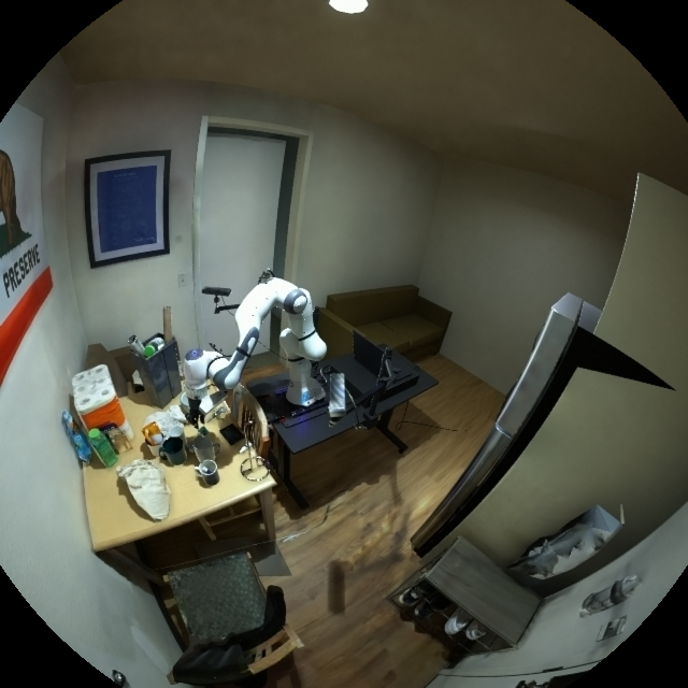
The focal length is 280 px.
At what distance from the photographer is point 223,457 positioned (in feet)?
3.78

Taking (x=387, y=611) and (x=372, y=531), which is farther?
(x=372, y=531)

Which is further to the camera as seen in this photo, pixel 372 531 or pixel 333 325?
pixel 333 325

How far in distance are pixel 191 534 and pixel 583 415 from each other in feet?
7.03

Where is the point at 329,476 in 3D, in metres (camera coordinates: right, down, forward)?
(-0.112, 1.021, 2.000)

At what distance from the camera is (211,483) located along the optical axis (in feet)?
3.28

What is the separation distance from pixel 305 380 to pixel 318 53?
1.84m

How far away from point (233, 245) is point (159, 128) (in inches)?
53.19

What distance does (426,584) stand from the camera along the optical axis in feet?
3.23

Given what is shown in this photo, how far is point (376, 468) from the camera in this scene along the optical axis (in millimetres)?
2131

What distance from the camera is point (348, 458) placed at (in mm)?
2185

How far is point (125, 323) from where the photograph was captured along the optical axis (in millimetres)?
1748

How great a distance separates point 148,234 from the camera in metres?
1.58

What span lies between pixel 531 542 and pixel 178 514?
1487 millimetres

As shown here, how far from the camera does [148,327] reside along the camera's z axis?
1908 mm

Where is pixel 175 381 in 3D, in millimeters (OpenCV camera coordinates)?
(-944, 208, 1378)

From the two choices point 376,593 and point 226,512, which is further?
point 226,512
